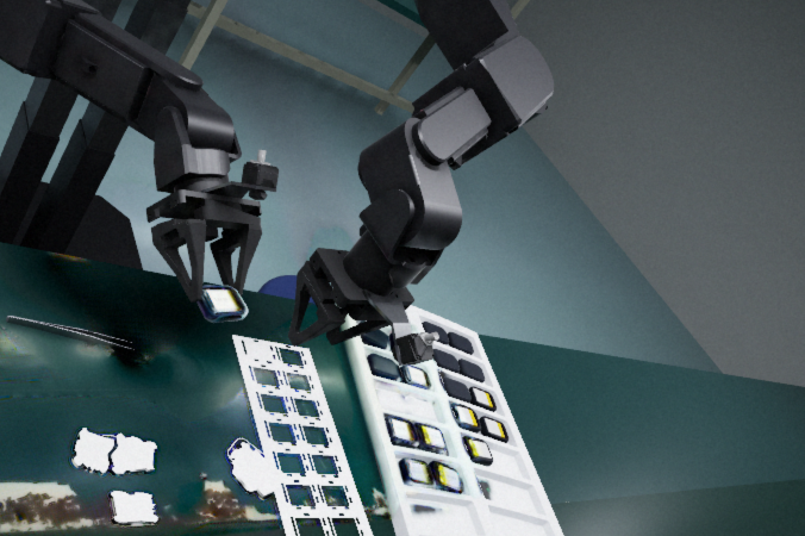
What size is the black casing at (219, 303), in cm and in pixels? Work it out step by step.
True span ~ 5.1 cm
Opposite edges: (197, 303), (245, 303)
Span in pixels = 245 - 197 = 48 px
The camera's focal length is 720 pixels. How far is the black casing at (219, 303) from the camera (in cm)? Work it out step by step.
Depth = focal length * true span / span in pixels = 720 * 5.1 / 48 = 76.5 cm
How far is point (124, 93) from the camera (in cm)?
76.1
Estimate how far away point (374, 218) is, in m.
0.64
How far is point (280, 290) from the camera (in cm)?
150.2
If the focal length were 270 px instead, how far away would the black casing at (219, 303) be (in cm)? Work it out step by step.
Depth = focal length * true span / span in pixels = 270 * 5.1 / 48 = 28.7 cm
